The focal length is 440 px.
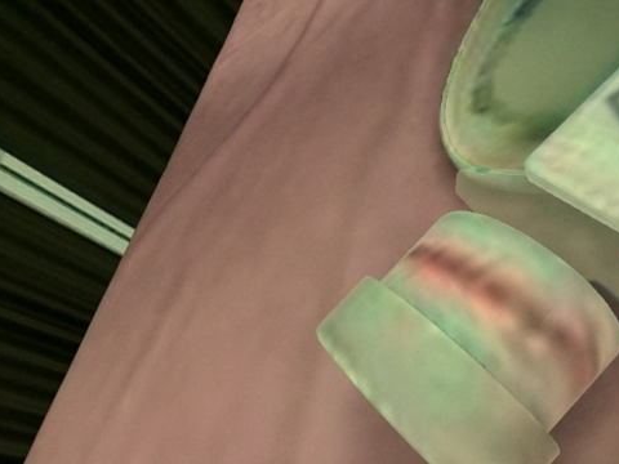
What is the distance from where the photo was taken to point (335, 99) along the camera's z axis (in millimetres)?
253

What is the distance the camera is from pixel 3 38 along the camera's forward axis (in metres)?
0.632

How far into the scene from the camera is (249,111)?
319mm

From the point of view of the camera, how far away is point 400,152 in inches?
7.67

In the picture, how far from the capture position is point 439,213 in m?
0.165

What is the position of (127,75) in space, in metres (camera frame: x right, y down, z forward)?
(-0.308, -0.265, 0.736)

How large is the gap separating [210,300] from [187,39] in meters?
0.682

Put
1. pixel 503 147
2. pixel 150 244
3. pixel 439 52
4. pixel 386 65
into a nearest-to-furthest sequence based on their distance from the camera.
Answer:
pixel 503 147, pixel 439 52, pixel 386 65, pixel 150 244

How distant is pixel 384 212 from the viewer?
0.182 metres

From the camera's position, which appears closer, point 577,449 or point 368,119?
point 577,449

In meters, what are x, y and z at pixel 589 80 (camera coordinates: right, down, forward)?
(0.091, -0.049, 0.143)

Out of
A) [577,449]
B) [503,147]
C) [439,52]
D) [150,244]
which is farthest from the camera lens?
[150,244]

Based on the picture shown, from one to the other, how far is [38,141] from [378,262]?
712mm

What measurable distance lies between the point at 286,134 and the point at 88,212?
0.610m

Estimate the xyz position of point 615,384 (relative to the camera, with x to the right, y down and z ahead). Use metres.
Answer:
(0.074, 0.037, 0.106)

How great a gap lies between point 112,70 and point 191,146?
0.471m

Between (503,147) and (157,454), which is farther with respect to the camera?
(157,454)

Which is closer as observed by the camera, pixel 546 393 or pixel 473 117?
pixel 546 393

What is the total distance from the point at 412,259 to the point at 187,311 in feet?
0.548

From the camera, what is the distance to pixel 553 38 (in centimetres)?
16.2

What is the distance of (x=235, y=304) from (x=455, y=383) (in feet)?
0.489

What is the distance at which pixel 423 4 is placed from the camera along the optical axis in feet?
0.814

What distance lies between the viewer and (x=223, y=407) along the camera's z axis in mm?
182
